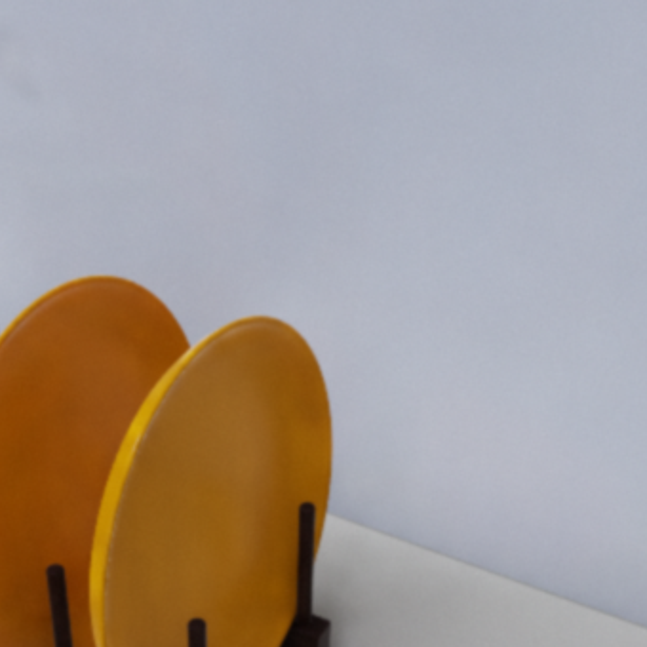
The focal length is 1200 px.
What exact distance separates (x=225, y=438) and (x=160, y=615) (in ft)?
0.286

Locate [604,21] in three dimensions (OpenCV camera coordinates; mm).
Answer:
(126, -133, 555)

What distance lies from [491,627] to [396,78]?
297mm

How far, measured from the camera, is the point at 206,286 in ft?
2.411

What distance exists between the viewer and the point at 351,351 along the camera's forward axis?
27.45 inches

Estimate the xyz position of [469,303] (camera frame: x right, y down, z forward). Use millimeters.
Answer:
(78, -10, 645)

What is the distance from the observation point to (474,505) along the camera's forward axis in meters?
0.693

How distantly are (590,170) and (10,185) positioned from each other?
0.386 meters

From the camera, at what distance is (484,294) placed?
2.093 feet

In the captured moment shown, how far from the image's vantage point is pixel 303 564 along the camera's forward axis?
0.595m

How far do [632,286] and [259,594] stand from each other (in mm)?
243

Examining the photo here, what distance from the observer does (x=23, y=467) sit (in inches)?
21.77

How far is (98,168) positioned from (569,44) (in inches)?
12.09

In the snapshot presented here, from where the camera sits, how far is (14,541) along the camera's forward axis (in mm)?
552

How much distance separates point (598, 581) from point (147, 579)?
28.0cm

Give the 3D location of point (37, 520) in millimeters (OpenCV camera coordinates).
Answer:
(-136, 94, 565)

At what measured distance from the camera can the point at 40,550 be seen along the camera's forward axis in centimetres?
56.9

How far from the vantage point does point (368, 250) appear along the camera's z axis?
0.665 metres
